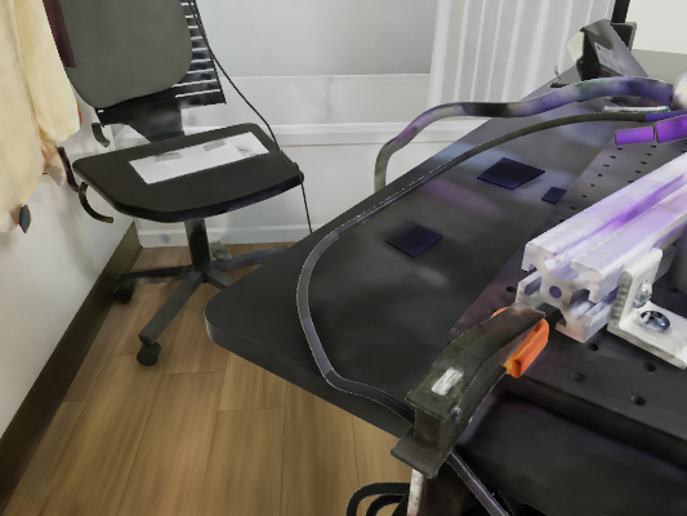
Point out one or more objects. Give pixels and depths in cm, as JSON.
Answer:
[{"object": "office chair", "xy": [121, 67], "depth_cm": 134.0}, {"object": "cord", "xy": [308, 329], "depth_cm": 26.9}]

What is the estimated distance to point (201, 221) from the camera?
145.9 centimetres

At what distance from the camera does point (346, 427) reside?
1185 mm

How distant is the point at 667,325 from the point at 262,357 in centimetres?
20.3

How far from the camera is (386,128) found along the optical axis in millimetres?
1715

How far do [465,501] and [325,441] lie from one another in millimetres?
941

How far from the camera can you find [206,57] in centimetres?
148.4

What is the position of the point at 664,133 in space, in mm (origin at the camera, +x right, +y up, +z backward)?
(187, 73, -310)

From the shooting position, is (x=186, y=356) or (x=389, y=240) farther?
(x=186, y=356)

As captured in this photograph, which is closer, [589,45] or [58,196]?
[589,45]

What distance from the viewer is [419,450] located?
20.0 centimetres

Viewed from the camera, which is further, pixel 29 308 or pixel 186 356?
pixel 186 356

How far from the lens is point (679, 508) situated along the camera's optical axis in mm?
200

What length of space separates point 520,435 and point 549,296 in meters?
0.071

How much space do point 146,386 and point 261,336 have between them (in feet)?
3.718

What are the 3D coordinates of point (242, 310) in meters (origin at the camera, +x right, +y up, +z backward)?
(-0.058, -0.030, -0.312)

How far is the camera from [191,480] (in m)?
1.081

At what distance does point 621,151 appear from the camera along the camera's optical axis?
19.34 inches
